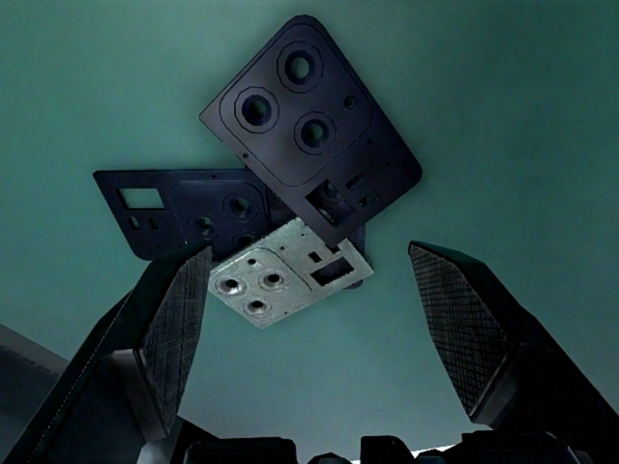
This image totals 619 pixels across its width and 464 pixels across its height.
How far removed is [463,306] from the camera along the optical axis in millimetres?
75

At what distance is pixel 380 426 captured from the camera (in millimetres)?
276

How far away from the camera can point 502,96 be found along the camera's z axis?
0.363 ft

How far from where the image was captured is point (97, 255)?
0.167 metres

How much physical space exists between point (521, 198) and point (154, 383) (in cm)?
14.9

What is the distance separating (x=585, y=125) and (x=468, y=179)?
0.042 meters

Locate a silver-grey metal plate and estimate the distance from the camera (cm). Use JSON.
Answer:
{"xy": [291, 248], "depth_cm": 14.5}

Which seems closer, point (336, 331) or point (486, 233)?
point (486, 233)

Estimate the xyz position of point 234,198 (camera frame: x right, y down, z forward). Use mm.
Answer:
(-32, -14, 134)

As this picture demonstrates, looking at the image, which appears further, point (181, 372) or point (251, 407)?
point (251, 407)

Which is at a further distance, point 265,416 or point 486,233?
point 265,416

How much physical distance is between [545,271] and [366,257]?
0.298 ft

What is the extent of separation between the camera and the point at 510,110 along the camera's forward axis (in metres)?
0.113

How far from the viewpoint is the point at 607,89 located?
0.108 meters

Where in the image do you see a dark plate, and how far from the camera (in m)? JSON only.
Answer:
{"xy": [290, 109], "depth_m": 0.108}

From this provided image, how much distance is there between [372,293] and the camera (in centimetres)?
17.4

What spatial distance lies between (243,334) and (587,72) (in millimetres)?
207

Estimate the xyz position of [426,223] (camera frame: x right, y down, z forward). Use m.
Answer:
(0.054, -0.004, 0.145)

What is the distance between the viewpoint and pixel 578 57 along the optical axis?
4.04 inches
